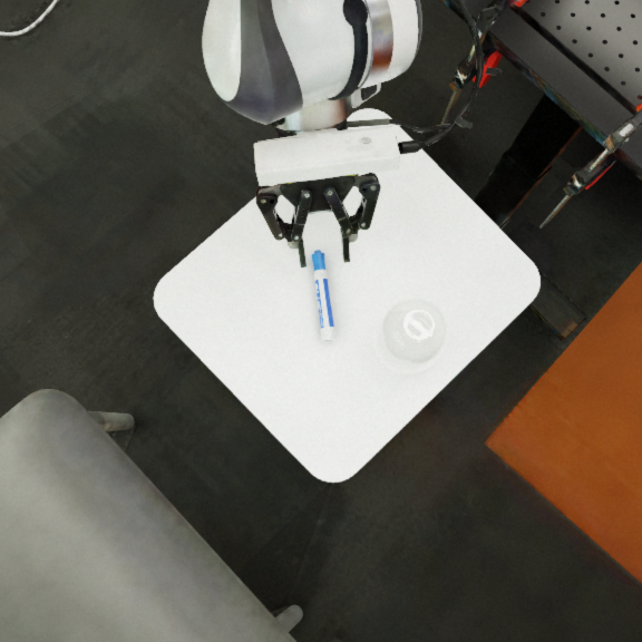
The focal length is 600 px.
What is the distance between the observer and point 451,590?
1.303 meters

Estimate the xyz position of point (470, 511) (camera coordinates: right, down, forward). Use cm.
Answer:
(33.4, 42.3, 133.6)

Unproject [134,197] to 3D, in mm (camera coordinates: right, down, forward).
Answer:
(-462, -305, 1489)

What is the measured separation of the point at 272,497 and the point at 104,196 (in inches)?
32.95

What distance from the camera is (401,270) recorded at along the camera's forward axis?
2.615 feet

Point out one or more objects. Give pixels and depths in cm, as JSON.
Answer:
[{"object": "clear cup", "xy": [398, 347], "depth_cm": 67.0}, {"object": "marker", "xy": [319, 278], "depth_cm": 77.7}]

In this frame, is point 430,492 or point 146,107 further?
point 146,107

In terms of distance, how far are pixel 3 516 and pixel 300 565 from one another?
2.108ft

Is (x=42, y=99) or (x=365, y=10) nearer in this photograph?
(x=365, y=10)

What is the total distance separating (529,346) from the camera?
1410 mm

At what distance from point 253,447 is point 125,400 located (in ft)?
1.042

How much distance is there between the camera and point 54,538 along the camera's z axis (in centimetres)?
90.2

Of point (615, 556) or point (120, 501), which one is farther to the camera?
point (615, 556)

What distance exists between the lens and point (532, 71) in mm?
729

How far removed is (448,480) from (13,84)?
146.6 centimetres

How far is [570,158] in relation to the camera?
1504 mm

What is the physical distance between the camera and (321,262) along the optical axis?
78.2 centimetres

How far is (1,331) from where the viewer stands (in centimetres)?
142.2
